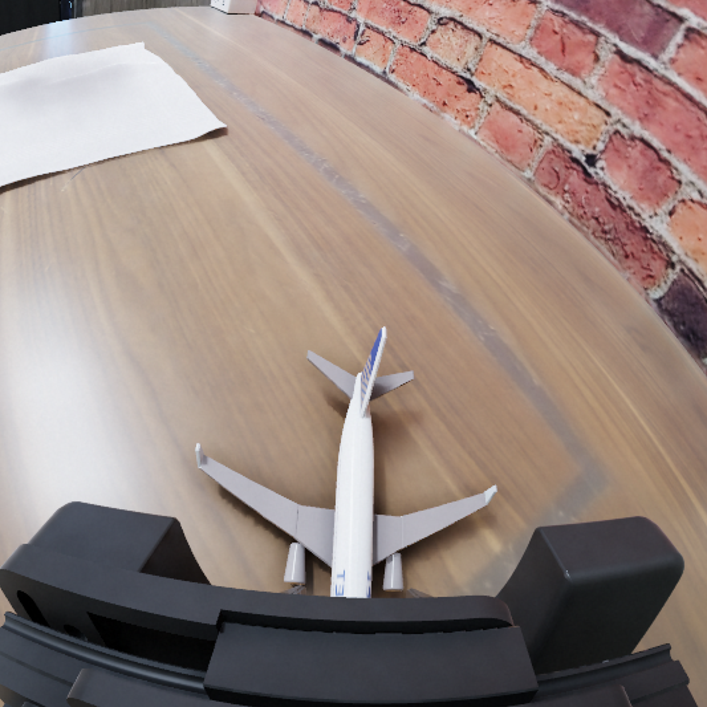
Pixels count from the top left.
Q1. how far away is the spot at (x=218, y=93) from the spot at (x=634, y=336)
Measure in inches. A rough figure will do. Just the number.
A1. 20

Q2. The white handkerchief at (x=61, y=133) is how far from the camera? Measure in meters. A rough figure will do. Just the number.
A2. 0.30

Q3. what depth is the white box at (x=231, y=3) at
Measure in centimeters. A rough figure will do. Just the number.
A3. 72

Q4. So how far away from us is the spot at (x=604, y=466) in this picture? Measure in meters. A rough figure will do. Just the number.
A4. 0.23

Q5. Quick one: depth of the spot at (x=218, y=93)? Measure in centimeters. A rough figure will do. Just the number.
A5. 41

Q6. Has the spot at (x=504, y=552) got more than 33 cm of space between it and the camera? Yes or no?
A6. No.

